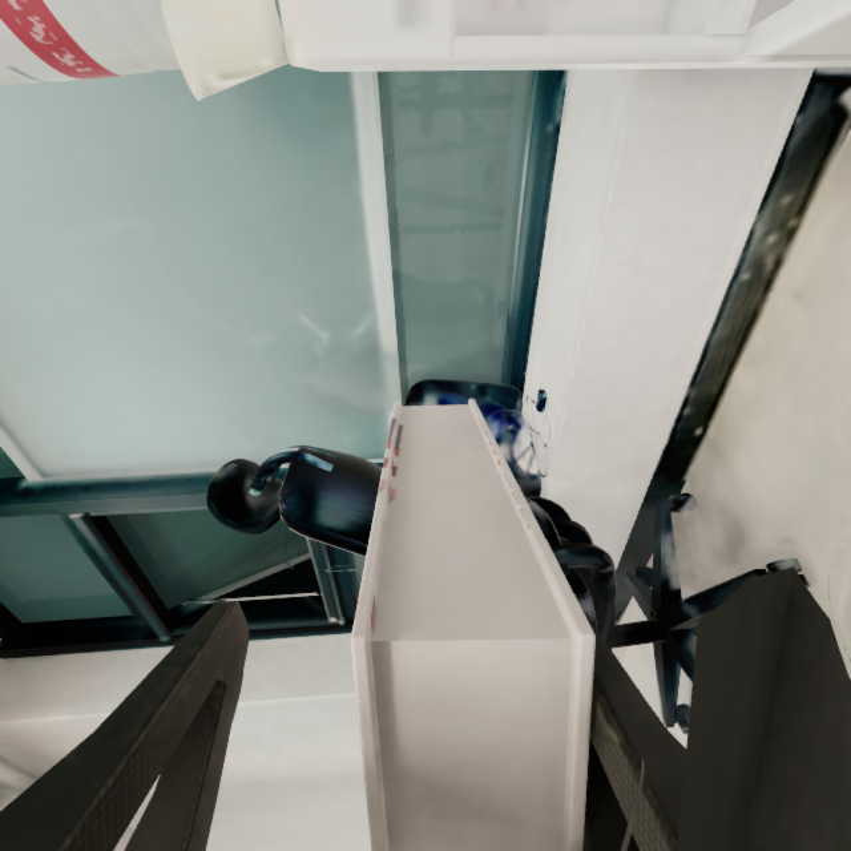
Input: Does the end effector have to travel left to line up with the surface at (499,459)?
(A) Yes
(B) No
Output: B
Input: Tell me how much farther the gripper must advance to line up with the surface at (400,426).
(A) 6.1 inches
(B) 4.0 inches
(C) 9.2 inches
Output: B
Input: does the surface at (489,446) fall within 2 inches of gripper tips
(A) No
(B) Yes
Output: A
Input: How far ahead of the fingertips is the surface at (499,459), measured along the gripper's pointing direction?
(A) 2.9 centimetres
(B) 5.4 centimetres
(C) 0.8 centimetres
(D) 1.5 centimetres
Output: B
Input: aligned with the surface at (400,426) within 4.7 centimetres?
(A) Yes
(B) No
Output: A
